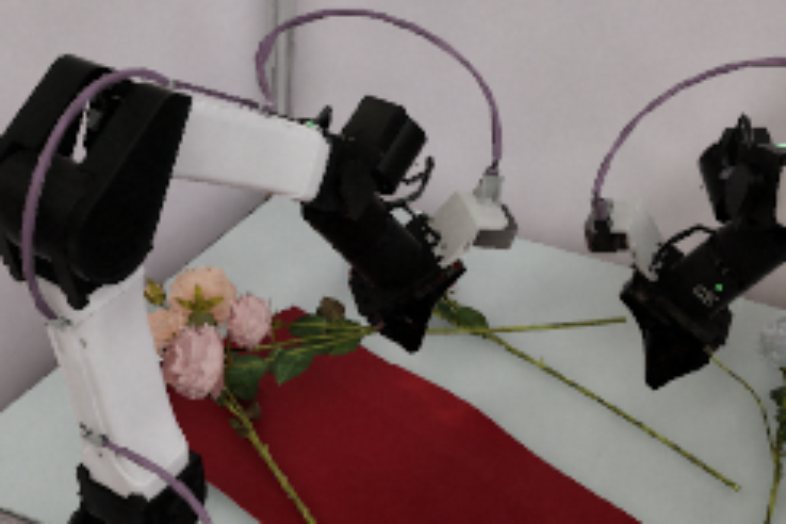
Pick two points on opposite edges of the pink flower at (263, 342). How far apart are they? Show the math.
True size ≈ 8.7 cm
Edge pixels: (244, 297), (282, 383)
Apparent size = √((282 − 244)² + (383 − 297)²) = 94 px
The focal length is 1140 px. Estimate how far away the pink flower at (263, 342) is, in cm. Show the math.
Distance = focal length × true size ÷ apparent size = 1140 × 8.7 ÷ 94 = 105.5 cm
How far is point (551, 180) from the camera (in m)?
1.490
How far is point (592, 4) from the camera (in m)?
1.357
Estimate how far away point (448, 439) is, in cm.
113.3
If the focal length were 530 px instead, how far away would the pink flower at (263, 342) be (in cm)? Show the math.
Distance = focal length × true size ÷ apparent size = 530 × 8.7 ÷ 94 = 49.1 cm
